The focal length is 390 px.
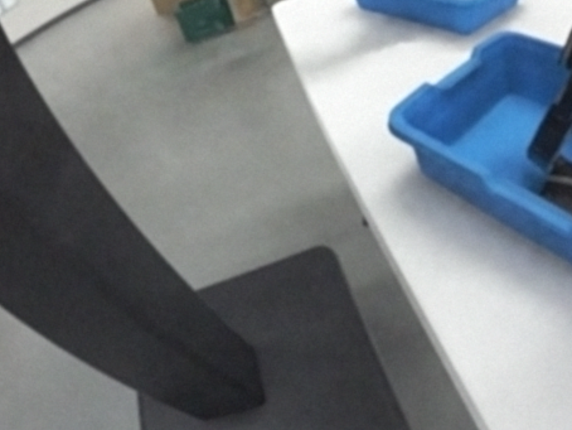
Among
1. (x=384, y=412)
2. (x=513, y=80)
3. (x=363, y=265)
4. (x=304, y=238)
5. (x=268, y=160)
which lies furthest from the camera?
(x=268, y=160)

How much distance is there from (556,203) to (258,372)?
0.697m

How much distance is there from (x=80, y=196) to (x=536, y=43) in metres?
0.552

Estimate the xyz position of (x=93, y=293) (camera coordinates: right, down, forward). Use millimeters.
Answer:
(-215, 90, 399)

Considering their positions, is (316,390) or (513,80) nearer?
(513,80)

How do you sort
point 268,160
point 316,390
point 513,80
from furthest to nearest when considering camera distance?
point 268,160 > point 316,390 > point 513,80

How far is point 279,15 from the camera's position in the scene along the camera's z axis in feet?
2.618

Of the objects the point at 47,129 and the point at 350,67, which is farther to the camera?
the point at 350,67

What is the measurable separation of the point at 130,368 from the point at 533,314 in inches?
20.98

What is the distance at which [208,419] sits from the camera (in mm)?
767

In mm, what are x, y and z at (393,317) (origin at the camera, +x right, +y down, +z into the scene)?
(302, 301, 1084)

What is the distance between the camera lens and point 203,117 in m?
2.123

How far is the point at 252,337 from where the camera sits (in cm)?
87.6

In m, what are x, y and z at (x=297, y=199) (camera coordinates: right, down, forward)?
(0.046, -0.058, 1.501)

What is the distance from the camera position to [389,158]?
41.6cm

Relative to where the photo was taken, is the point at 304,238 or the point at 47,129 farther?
the point at 304,238

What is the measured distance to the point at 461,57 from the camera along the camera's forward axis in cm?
50.3

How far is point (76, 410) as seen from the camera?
3.869 ft

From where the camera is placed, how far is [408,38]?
1.897ft

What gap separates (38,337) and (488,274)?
70.09 inches

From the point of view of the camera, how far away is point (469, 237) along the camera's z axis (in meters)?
0.324

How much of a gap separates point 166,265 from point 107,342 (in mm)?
156

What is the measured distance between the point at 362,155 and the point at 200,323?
387 millimetres
